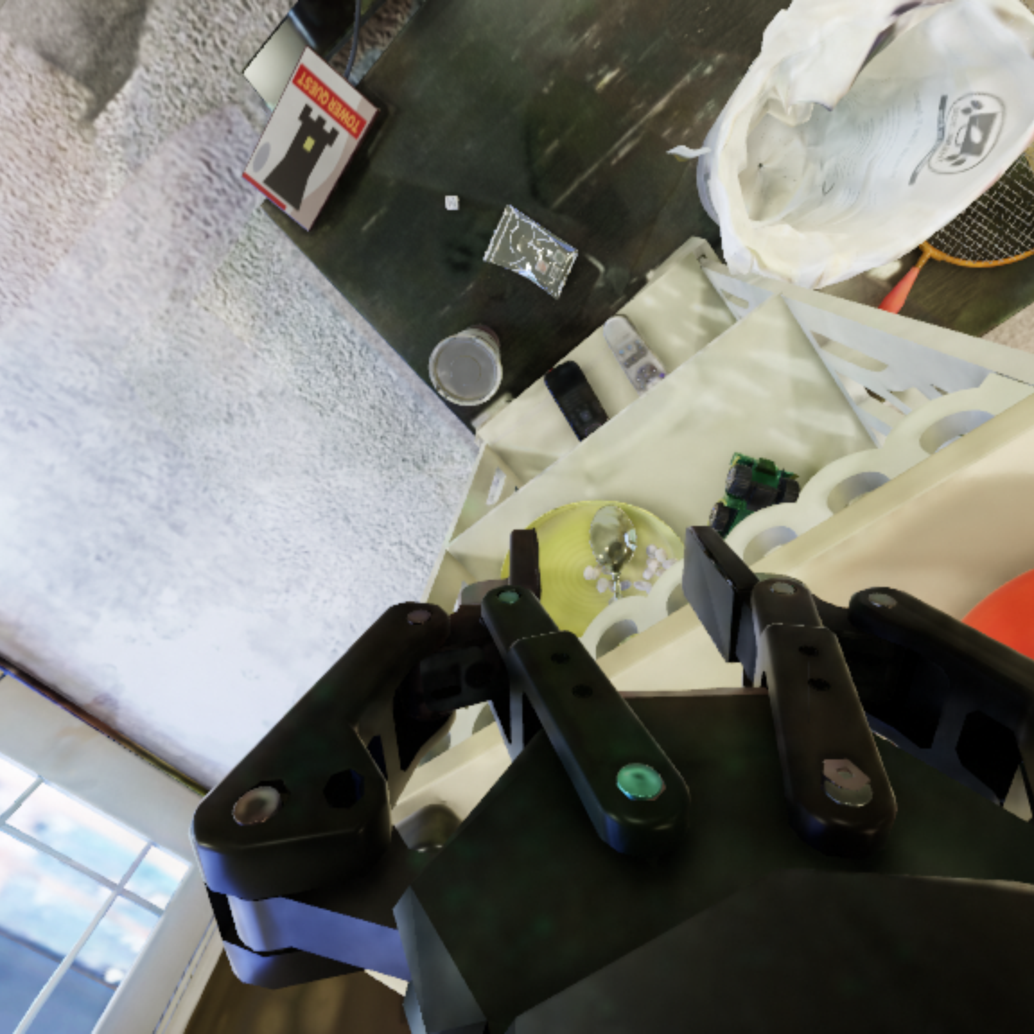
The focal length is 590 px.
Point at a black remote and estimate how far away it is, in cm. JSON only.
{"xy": [571, 397], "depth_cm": 80.6}
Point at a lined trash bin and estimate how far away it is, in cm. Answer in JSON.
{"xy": [909, 140], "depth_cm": 55.8}
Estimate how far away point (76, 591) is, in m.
1.60
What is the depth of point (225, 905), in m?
0.08
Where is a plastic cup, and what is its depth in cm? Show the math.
Location: (467, 383)
Edge pixels: (465, 328), (465, 405)
Size in the image = 405 - 328 = 77 px
Actual size: about 10.0 cm
Distance from the camera = focal length * actual size / size in the image = 590 * 10.0 / 77 = 76.6 cm
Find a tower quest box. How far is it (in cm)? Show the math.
Location: (298, 124)
Edge pixels: (273, 202), (343, 77)
Size in the image = sqrt((343 - 273)^2 + (202 - 77)^2) = 143 px
Actual size: about 17.9 cm
Distance from the camera = focal length * actual size / size in the image = 590 * 17.9 / 143 = 73.9 cm
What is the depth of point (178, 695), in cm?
176.0
